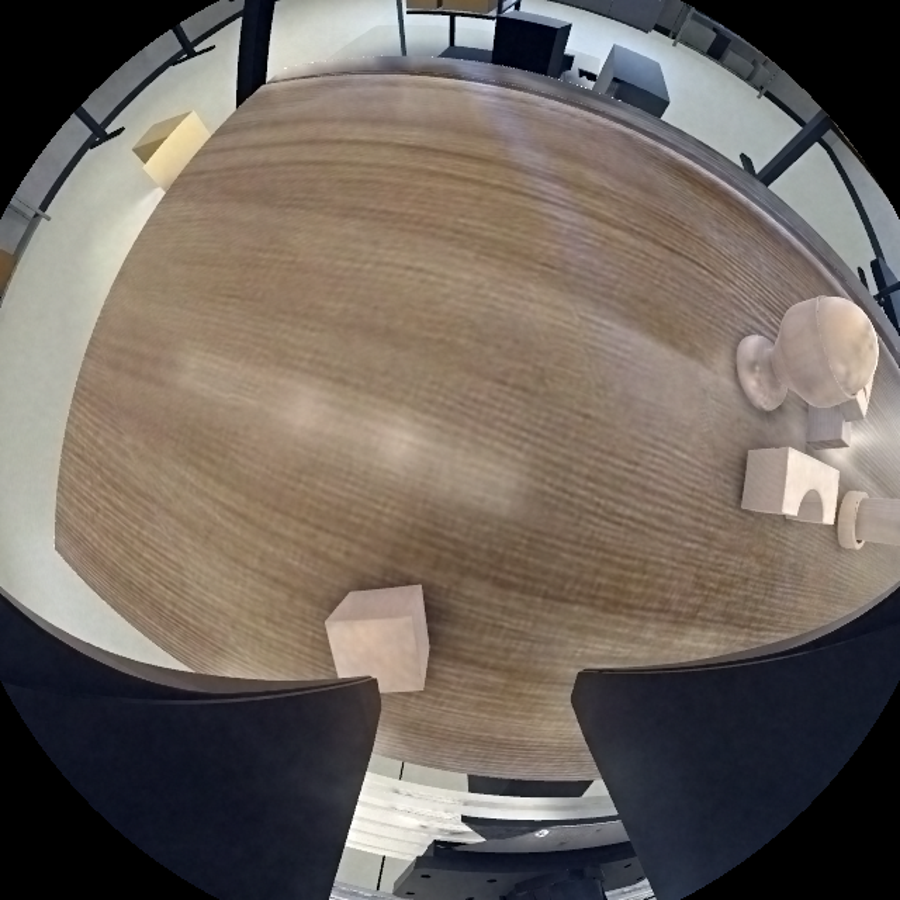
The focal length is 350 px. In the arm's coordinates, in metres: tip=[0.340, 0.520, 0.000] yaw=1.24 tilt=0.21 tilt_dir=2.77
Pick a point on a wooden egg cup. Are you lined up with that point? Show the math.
Wooden egg cup: at (798, 335)
Where the gripper would land: (466, 609)
Error right in the picture ≈ 0.137 m
Error up in the picture ≈ 0.108 m
Picture right, in the arm's axes = (cos(yaw), sin(yaw)) = (cos(1.24), sin(1.24)) = (0.325, 0.946)
Picture up, in the arm's axes = (-sin(yaw), cos(yaw)) = (-0.946, 0.325)
Move = error right × picture right + error up × picture up = 0.137 × (0.325, 0.946) + 0.108 × (-0.946, 0.325) = (-0.058, 0.165) m
Target = tip + move = (0.340, 0.520) + (-0.058, 0.165) = (0.282, 0.685) m
Distance to move = √((-0.058)² + 0.165²) = 0.175 m
Lined up (within 0.02 m)? 0.175 ≥ 0.02, so no
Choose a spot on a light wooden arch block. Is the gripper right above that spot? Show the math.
Light wooden arch block: at (810, 485)
Where the gripper would land: (466, 609)
Error right in the picture ≈ 0.164 m
Error up in the picture ≈ 0.045 m
Picture right, in the arm's axes = (cos(yaw), sin(yaw)) = (cos(1.24), sin(1.24)) = (0.325, 0.946)
Picture up, in the arm's axes = (-sin(yaw), cos(yaw)) = (-0.946, 0.325)
Move = error right × picture right + error up × picture up = 0.164 × (0.325, 0.946) + 0.045 × (-0.946, 0.325) = (0.011, 0.170) m
Target = tip + move = (0.340, 0.520) + (0.011, 0.170) = (0.351, 0.690) m
Distance to move = √(0.011² + 0.170²) = 0.170 m
Lined up (within 0.02 m)? 0.170 ≥ 0.02, so no
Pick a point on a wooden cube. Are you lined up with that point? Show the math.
Wooden cube: at (387, 634)
Where the gripper would land: (466, 609)
Error right in the picture ≈ -0.027 m
Error up in the picture ≈ 0.004 m
Picture right, in the arm's axes = (cos(yaw), sin(yaw)) = (cos(1.24), sin(1.24)) = (0.325, 0.946)
Picture up, in the arm's axes = (-sin(yaw), cos(yaw)) = (-0.946, 0.325)
Move = error right × picture right + error up × picture up = -0.027 × (0.325, 0.946) + 0.004 × (-0.946, 0.325) = (-0.013, -0.024) m
Target = tip + move = (0.340, 0.520) + (-0.013, -0.024) = (0.327, 0.496) m
Distance to move = √((-0.013)² + (-0.024)²) = 0.027 m
Lined up (within 0.02 m)? 0.027 ≥ 0.02, so no
